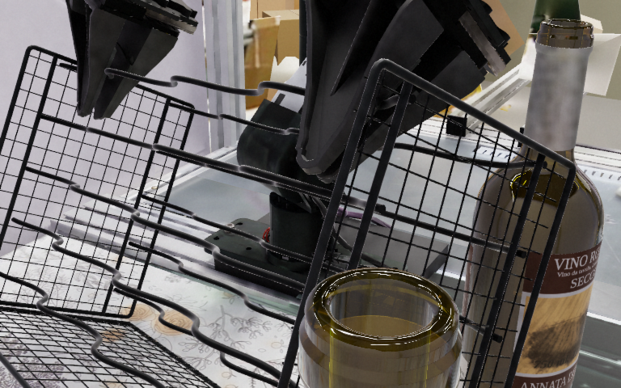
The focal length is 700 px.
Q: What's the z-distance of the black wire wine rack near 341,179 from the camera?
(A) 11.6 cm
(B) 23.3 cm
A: B
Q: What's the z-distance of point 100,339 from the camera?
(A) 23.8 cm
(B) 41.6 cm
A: B
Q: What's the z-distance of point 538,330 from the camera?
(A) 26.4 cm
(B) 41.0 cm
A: B
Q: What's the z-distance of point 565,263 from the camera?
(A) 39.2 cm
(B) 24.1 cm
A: A
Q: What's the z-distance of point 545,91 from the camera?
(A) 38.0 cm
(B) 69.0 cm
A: A
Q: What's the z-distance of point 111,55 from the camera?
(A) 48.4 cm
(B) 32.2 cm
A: A
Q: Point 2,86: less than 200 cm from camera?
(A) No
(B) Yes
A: B
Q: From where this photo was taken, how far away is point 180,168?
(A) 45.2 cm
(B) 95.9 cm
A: B
